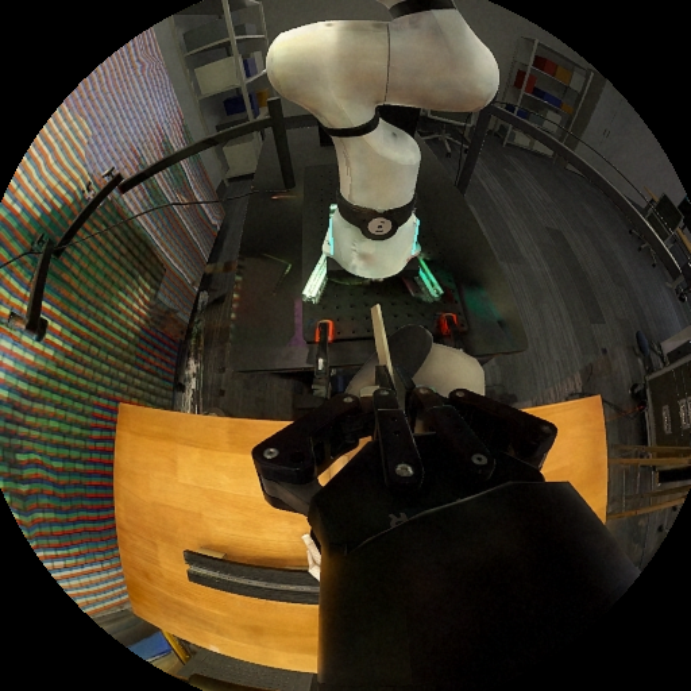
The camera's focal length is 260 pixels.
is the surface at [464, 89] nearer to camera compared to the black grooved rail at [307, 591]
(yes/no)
Yes
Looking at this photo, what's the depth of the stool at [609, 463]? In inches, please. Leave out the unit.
28.6
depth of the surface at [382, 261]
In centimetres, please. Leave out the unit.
40.5
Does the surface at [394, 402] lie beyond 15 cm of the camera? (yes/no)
No
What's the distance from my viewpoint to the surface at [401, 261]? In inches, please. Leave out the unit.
16.8
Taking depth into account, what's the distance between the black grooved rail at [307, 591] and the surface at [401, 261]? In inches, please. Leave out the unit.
22.8
